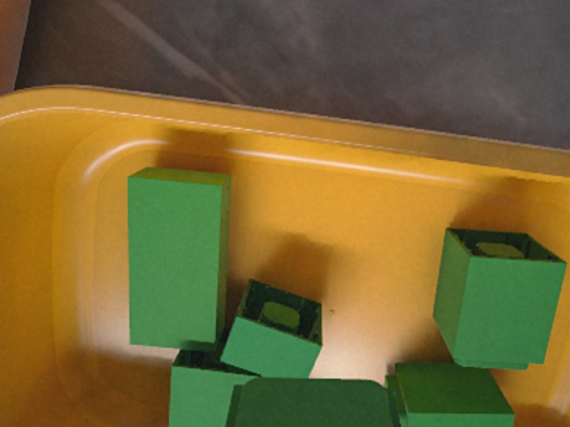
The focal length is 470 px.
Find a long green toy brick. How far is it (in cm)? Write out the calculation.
Position in the image: (181, 291)
Opposite edges: (171, 347), (180, 170)
Size in pixels = √((180 - 171)² + (347 - 170)²) = 177 px
Actual size ≈ 6.6 cm
Depth = focal length × actual size / size in pixels = 470 × 6.6 / 177 = 17.5 cm
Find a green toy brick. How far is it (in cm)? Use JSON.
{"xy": [507, 295], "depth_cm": 15.7}
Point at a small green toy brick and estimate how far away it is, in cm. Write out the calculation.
Position in the image: (263, 336)
Opposite edges: (233, 321), (320, 352)
Size in pixels = √((320 - 233)² + (352 - 321)²) = 92 px
Actual size ≈ 3.2 cm
Depth = focal length × actual size / size in pixels = 470 × 3.2 / 92 = 16.3 cm
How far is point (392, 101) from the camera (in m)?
0.174
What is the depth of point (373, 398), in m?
0.084
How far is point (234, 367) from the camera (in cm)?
17.0
